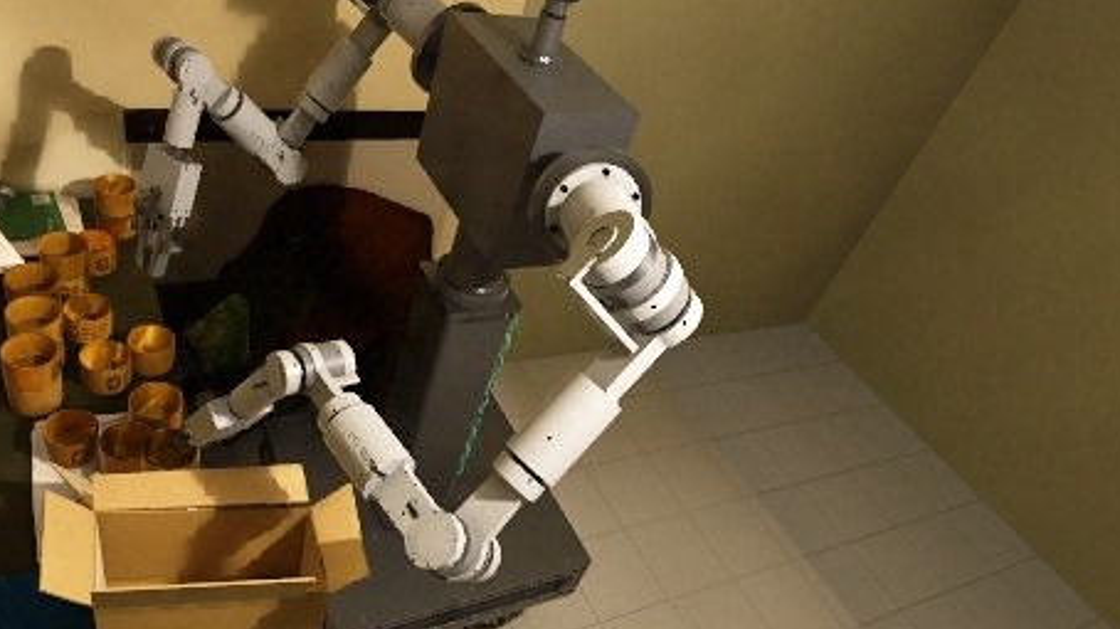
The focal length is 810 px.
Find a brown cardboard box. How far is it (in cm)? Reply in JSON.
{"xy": [203, 556], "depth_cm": 114.8}
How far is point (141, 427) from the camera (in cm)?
134.2
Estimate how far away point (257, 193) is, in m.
2.024
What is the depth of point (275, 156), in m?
1.522
